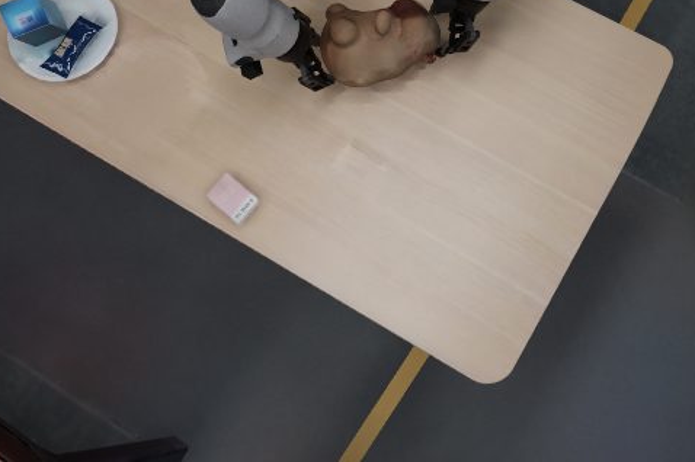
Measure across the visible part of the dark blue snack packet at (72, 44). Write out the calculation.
True size ≈ 11.8 cm
Endpoints: (52, 72), (90, 21)
Size in pixels = √((90 - 52)² + (72 - 21)²) = 64 px
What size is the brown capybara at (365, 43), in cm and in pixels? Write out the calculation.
True size ≈ 21.0 cm
Endpoints: (319, 47), (440, 37)
Size in pixels = √((440 - 319)² + (47 - 37)²) = 121 px
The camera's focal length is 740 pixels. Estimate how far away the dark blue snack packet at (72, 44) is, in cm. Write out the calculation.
Depth = focal length · true size / size in pixels = 740 · 11.8 / 64 = 136.4 cm
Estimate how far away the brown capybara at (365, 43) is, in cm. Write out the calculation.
Depth = focal length · true size / size in pixels = 740 · 21.0 / 121 = 128.4 cm
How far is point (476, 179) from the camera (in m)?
1.304
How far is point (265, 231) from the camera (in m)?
1.293
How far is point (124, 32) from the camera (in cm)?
139.9
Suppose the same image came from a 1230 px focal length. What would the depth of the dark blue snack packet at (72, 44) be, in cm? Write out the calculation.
Depth = focal length · true size / size in pixels = 1230 · 11.8 / 64 = 226.8 cm
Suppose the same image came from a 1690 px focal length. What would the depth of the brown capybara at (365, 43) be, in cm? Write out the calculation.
Depth = focal length · true size / size in pixels = 1690 · 21.0 / 121 = 293.3 cm
